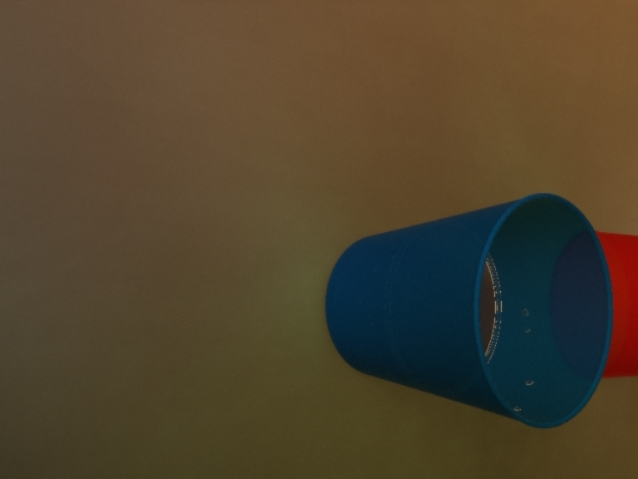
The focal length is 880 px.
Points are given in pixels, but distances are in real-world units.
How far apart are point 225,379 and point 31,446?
71 millimetres

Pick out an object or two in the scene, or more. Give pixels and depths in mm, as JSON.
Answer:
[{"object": "blue plastic cup", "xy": [512, 298], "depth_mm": 339}]

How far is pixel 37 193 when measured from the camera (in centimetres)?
26.0

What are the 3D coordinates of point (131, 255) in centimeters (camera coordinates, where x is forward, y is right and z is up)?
(28.1, -6.0, -0.5)

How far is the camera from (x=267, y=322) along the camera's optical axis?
316 millimetres

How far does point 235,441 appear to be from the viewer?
0.305 meters

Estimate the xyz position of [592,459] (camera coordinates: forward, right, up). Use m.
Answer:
(0.452, 0.140, -0.112)

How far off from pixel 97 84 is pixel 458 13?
0.611ft

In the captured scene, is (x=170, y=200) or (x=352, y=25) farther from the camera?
(x=352, y=25)

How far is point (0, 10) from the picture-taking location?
25.5 cm

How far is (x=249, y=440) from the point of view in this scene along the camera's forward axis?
0.309 m

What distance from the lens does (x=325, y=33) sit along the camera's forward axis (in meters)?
0.340

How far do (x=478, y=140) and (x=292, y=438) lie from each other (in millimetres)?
164

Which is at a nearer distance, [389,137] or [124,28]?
[124,28]

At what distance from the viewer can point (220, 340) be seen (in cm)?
30.2

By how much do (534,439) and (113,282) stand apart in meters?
0.235

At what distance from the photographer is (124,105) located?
0.281m

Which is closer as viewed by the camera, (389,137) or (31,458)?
(31,458)
